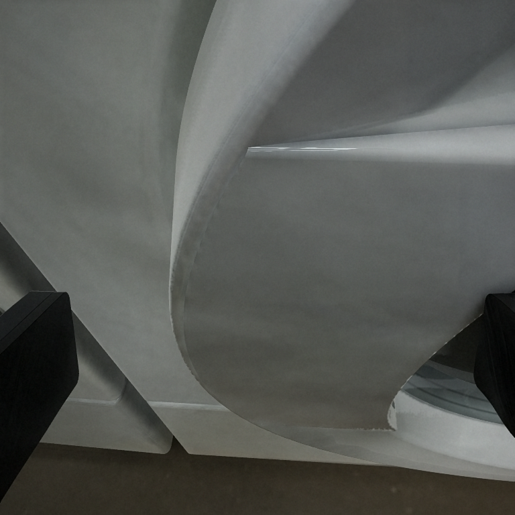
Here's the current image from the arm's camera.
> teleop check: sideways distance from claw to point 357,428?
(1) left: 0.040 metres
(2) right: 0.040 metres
(2) right: 0.040 metres
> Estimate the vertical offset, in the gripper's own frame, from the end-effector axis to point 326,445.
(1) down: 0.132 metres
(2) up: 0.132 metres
(1) down: 0.132 metres
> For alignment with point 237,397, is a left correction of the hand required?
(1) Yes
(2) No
(1) Yes
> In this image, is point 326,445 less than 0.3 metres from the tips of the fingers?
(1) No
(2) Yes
(2) Yes
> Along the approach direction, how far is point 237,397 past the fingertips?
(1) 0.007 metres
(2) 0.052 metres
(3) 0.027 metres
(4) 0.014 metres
(2) 0.052 metres
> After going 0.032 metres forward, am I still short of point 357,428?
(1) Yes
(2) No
(1) Yes
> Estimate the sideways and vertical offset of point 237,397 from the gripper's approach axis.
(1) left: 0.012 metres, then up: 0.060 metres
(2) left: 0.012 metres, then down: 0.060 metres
(2) left: 0.012 metres, then down: 0.060 metres
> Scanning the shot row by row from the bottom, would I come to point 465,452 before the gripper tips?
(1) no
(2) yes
(2) yes
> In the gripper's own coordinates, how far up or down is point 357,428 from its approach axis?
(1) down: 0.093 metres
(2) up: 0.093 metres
(1) down: 0.093 metres
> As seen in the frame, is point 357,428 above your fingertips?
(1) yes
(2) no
(2) no
